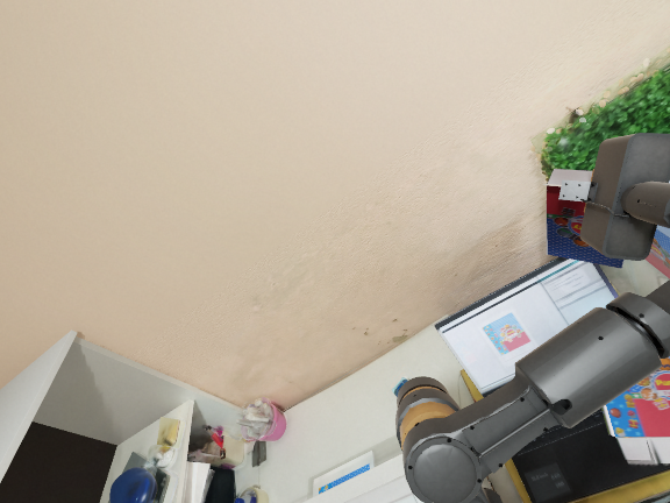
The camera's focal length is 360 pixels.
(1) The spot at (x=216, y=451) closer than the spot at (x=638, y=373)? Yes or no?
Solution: No.
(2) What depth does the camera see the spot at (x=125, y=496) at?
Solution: 93.0 centimeters.
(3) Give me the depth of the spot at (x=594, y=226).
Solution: 46.2 centimeters.
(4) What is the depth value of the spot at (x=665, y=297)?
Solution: 29.6 centimeters.
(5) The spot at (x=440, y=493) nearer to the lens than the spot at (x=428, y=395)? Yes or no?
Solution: Yes.
